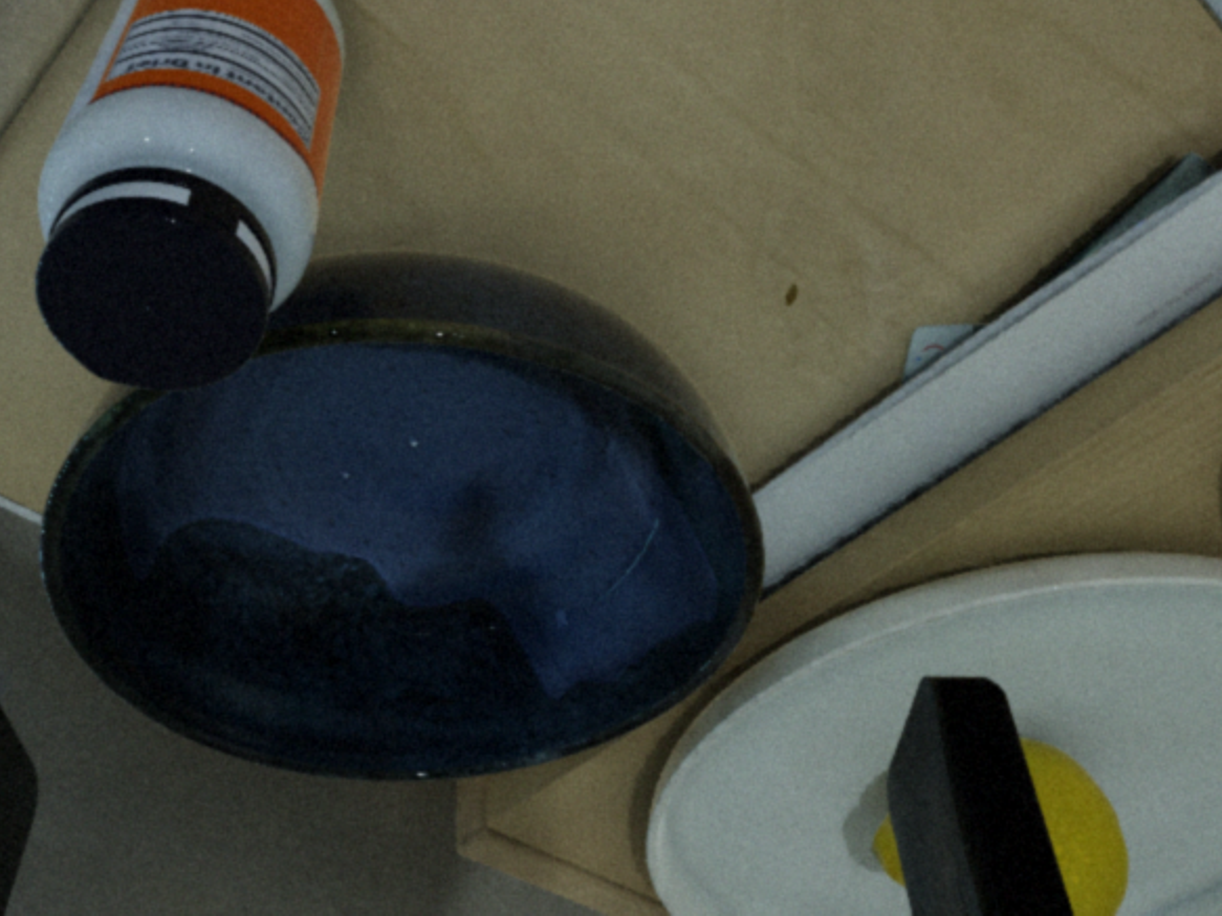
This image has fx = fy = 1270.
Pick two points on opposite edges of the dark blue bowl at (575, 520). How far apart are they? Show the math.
True size ≈ 17.6 cm
Edges: (41, 515), (758, 515)
Size in the image = 758 - 41 = 717 px
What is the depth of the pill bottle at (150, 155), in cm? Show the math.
True size ≈ 4.8 cm
Edges: (56, 139), (322, 184)
Size in the image = sqrt((322 - 56)^2 + (184 - 139)^2) = 270 px
Distance from the camera = focal length * true size / size in the image = 1270 * 4.8 / 270 = 22.6 cm
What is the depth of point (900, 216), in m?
0.34
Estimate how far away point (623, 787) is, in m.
0.46
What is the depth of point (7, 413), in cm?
37.3
